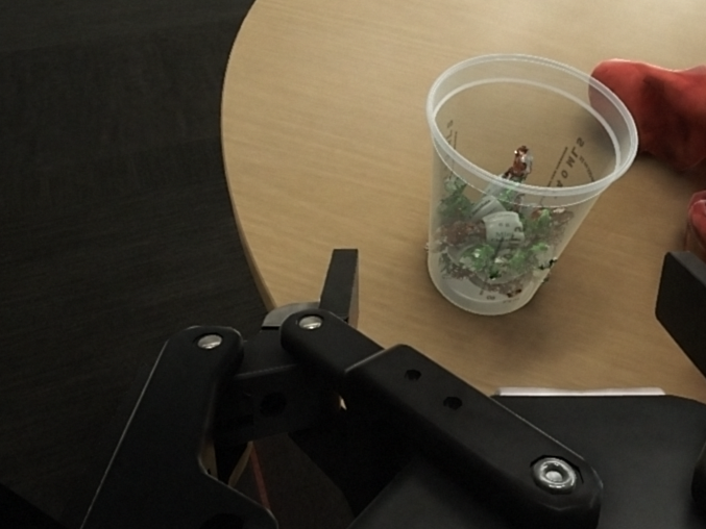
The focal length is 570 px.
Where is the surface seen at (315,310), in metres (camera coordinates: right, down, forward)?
(-0.007, 0.009, 0.119)

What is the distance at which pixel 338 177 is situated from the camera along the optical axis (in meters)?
0.370

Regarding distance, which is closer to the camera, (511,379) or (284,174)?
(511,379)

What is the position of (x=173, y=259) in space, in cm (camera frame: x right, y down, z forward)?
(-36.5, -1.8, 122.9)

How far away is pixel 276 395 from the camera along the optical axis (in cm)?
11.8

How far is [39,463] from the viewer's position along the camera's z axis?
3.252 ft

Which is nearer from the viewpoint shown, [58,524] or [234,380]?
[234,380]

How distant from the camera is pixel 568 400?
3.80 inches

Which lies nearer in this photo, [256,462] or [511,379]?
[511,379]

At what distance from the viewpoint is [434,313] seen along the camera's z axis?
0.312 metres

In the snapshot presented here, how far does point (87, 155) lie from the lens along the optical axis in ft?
4.600

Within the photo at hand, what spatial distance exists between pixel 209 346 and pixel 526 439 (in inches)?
2.36

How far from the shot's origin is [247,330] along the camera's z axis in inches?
44.67

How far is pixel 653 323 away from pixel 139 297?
1.042m

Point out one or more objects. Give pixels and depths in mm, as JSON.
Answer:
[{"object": "clear cup", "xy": [500, 115], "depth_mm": 284}]

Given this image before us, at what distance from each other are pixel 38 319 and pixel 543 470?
48.40 inches

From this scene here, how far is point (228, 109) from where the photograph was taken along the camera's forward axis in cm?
40.7

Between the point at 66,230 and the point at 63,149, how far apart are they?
0.867 feet
